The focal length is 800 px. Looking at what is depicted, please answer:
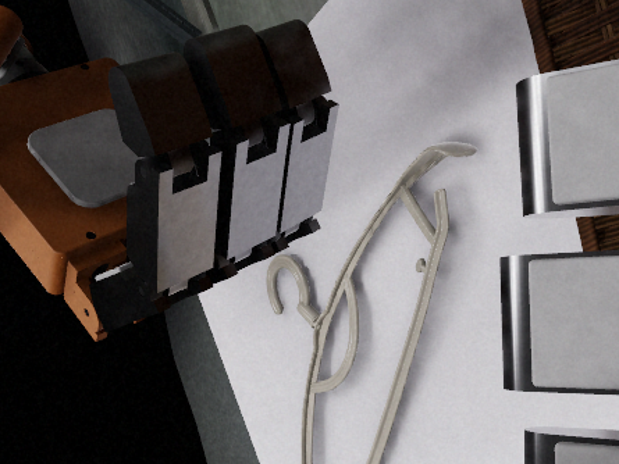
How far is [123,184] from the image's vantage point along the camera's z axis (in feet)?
1.430

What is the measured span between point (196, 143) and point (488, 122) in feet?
0.840

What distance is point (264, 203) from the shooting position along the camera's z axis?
367 mm

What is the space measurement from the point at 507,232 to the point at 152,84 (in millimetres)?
292

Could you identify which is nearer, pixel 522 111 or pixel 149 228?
pixel 522 111

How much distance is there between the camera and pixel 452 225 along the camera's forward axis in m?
0.563

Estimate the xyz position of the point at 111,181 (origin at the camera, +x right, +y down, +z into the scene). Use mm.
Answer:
(-107, -28, 435)

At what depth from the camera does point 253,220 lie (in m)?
0.368

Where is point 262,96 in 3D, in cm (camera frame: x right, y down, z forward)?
(-2.0, -5.7, 34.2)

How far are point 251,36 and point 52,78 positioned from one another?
18.9 centimetres

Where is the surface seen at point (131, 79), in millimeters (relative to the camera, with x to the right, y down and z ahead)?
(-68, -58, 308)

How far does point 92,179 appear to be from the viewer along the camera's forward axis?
0.431 metres

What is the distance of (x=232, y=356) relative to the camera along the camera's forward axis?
81.5 cm

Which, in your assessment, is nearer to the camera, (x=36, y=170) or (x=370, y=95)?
(x=36, y=170)

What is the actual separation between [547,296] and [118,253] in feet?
0.964

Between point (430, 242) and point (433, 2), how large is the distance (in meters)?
0.162

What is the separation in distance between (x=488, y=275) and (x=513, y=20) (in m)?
0.165

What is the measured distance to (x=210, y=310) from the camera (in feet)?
2.747

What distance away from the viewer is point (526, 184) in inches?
6.70

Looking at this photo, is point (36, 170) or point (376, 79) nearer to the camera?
point (36, 170)

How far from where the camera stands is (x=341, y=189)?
2.129ft

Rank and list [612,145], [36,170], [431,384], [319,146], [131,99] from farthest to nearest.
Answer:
[431,384] > [36,170] > [319,146] > [131,99] > [612,145]

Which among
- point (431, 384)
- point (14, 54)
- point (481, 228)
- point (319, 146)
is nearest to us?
point (14, 54)
